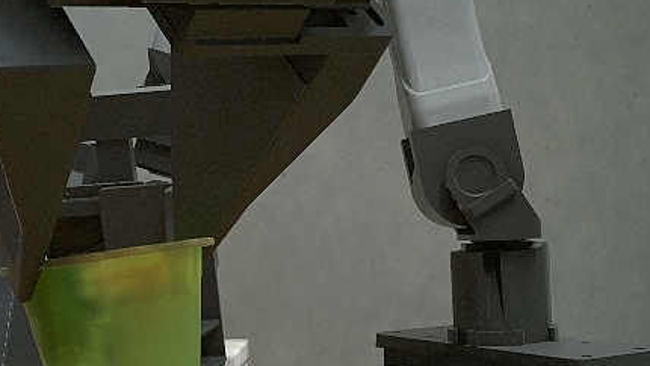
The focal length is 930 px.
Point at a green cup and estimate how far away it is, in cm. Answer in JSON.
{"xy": [105, 325], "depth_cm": 22.5}
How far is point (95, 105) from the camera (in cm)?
51.9
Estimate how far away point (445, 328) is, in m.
0.678
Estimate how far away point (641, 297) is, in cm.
137.6
